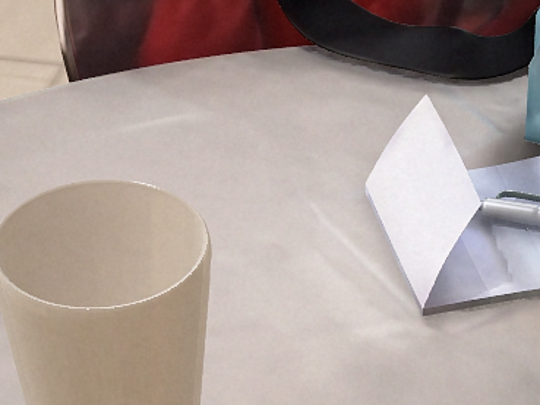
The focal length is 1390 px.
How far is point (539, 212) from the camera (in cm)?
58.7
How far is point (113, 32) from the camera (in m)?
0.715
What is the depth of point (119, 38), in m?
0.717
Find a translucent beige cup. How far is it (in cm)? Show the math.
Location: (129, 396)
Endpoints: (12, 350), (204, 350)
Apparent size = 204 - 12 = 192 px
Real size: about 6.1 cm
Distance = focal length * real size / apparent size = 1390 * 6.1 / 192 = 44.2 cm
